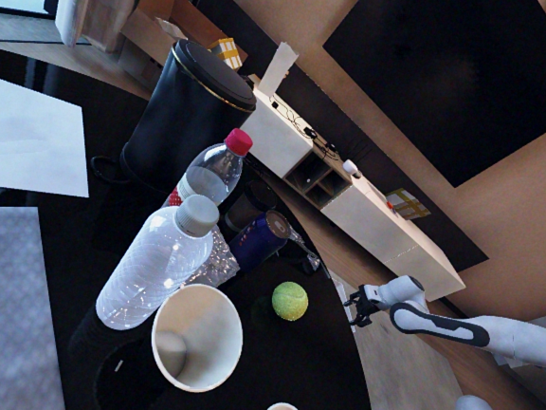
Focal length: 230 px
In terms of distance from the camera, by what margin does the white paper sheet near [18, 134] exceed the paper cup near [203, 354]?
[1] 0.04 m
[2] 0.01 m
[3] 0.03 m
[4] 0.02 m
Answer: 1
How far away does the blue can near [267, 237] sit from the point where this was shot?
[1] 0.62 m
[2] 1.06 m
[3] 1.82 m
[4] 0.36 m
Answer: 4
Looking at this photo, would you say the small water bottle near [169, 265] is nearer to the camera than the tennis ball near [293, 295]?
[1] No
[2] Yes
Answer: 2
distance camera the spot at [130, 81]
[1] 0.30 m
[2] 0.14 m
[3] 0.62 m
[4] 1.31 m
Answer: 4
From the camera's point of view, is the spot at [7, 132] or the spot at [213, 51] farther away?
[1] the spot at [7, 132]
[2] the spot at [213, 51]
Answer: 2
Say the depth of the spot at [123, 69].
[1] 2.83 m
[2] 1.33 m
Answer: 2
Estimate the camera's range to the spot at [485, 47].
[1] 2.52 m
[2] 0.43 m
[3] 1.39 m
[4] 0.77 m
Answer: 3
